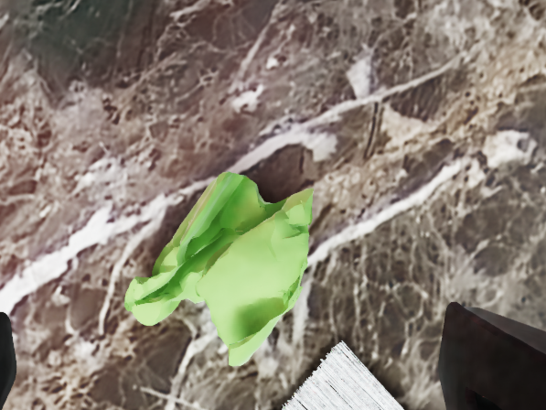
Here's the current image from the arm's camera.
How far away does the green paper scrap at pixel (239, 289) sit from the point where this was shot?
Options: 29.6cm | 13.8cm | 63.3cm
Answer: 13.8cm
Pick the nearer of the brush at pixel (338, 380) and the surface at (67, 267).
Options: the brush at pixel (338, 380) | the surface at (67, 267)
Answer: the brush at pixel (338, 380)
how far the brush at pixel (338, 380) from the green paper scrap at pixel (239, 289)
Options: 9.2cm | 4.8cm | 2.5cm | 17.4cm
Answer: 4.8cm
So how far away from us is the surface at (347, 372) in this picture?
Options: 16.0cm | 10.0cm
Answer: 16.0cm
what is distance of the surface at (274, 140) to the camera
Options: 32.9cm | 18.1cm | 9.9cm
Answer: 18.1cm
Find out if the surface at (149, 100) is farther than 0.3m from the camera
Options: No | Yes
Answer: No
